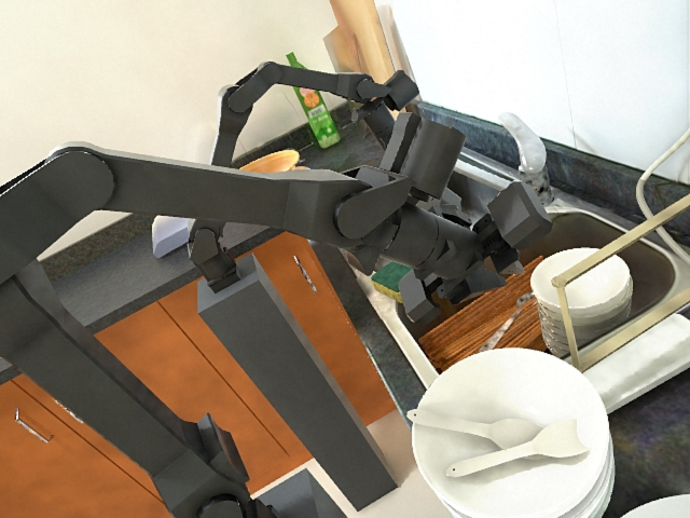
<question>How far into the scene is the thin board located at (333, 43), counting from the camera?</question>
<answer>~49.8 in</answer>
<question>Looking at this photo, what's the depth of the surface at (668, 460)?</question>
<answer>~15.0 in</answer>
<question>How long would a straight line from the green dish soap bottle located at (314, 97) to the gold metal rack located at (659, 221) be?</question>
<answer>~46.3 in</answer>
